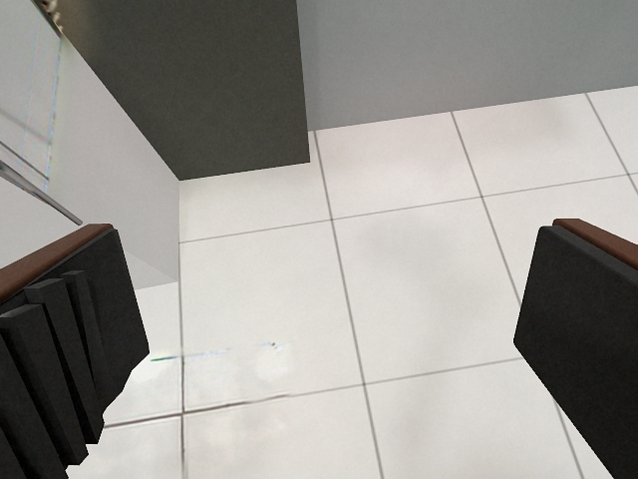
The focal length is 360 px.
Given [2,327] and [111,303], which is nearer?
[2,327]

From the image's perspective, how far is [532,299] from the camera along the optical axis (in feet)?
0.214

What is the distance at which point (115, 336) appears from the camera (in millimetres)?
62

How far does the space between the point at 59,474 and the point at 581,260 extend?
0.076 m

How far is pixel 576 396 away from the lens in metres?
0.054

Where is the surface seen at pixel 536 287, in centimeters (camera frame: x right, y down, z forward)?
(3.8, 0.8, 6.4)

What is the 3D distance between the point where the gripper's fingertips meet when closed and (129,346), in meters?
0.038

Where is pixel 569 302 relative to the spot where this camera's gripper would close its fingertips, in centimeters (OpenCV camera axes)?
(3.6, 0.0, -1.3)

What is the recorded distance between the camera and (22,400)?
0.135 feet

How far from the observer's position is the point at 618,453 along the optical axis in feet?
0.152

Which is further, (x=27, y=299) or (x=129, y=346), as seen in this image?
(x=129, y=346)

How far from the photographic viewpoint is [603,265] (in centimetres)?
4.9

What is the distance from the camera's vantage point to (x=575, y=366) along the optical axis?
5.4 centimetres

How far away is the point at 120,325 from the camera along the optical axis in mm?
63

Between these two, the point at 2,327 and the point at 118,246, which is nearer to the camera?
the point at 2,327

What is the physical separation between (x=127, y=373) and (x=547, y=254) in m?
0.076

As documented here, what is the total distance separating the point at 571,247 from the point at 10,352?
2.95 inches

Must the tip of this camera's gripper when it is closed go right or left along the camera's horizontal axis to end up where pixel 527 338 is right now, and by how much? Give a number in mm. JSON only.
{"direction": "right", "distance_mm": 36}

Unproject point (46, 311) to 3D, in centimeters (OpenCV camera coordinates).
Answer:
(-3.4, 0.9, 4.5)

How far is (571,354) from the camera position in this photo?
0.181 feet

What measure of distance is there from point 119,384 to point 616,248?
0.081m

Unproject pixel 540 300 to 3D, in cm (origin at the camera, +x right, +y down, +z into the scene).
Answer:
(3.8, 1.1, 6.3)
